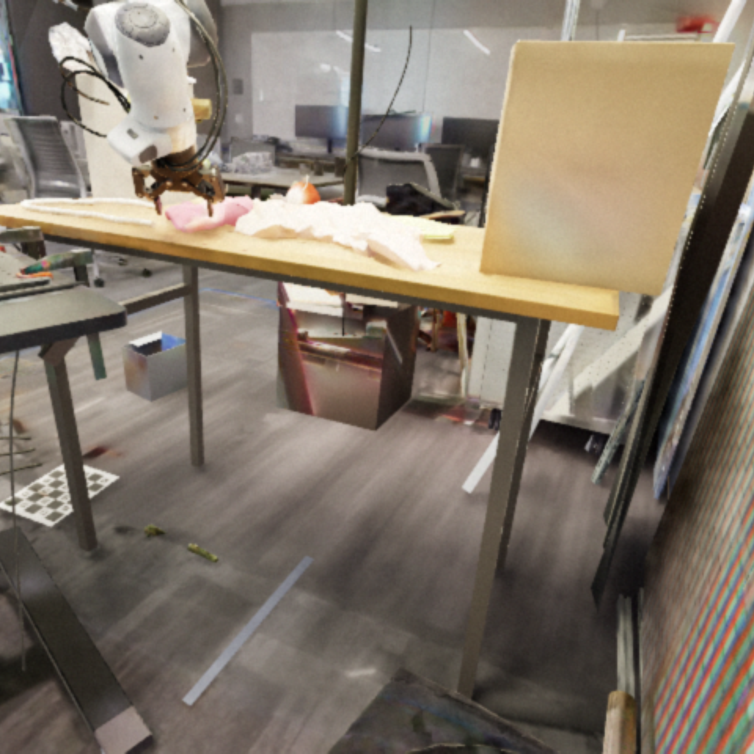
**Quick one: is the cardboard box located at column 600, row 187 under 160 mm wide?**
No

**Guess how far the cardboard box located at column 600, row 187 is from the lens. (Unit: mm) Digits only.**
743

